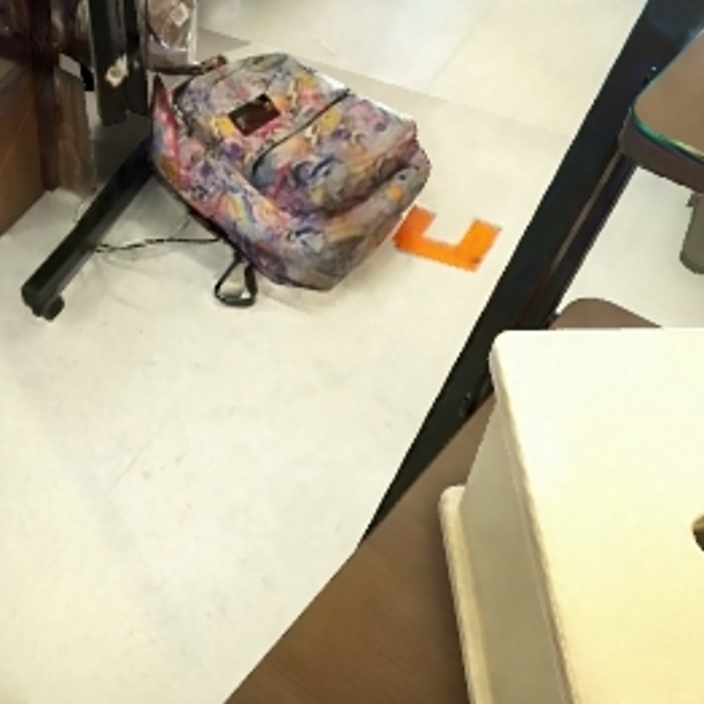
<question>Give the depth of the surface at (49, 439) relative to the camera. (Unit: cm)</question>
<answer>124.6</answer>
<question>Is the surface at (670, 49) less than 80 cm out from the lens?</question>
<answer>yes</answer>
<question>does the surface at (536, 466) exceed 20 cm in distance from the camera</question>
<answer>yes</answer>
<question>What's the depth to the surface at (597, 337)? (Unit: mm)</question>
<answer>318</answer>
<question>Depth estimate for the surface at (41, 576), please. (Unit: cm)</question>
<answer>110.9</answer>
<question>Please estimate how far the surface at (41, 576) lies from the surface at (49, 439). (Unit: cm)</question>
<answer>21.4</answer>
